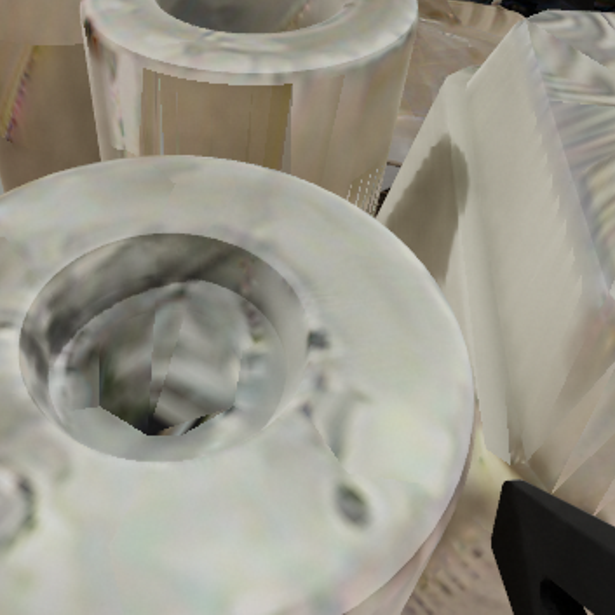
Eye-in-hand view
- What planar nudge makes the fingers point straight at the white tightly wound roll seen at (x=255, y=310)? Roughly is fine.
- right 1 cm, then up 3 cm
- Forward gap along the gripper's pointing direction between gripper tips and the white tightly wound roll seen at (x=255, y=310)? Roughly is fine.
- 2 cm
